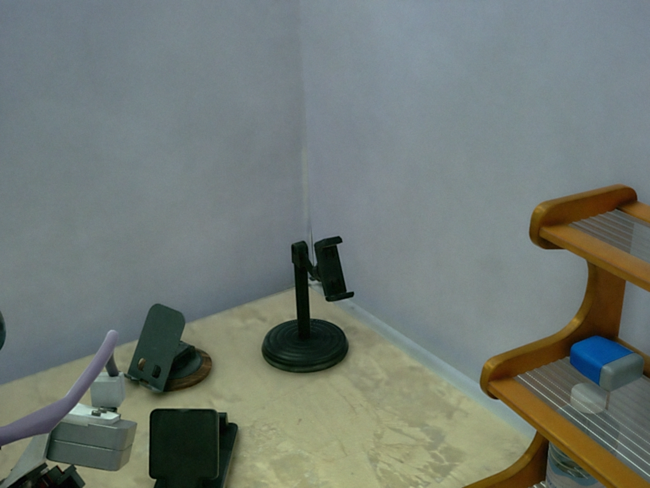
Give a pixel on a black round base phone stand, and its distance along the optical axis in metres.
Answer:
(304, 345), 0.975 metres

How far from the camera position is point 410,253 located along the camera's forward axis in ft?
3.260

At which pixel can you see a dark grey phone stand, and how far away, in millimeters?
[162, 368], 919 millimeters

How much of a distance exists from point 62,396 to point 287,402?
274 mm

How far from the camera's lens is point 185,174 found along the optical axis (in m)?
1.045

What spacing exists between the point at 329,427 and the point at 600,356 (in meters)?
0.330

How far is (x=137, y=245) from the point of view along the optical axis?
1.041 metres

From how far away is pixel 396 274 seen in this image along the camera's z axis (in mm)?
1033

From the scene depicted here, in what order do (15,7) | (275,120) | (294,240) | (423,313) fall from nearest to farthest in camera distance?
(15,7) < (423,313) < (275,120) < (294,240)

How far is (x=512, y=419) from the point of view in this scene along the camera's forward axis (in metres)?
0.880

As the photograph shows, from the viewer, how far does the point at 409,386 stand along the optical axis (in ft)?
3.027

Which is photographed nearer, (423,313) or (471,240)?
(471,240)

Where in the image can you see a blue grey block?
[619,367]

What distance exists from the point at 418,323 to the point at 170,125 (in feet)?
1.378

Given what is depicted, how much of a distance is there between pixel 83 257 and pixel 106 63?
0.253 m

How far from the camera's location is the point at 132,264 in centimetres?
104.5

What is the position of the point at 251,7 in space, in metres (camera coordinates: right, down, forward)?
(-0.098, -0.315, 1.018)

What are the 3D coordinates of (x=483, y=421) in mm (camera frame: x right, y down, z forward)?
(177, 199, 856)

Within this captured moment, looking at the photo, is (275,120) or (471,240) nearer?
(471,240)

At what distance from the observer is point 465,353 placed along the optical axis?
952 millimetres
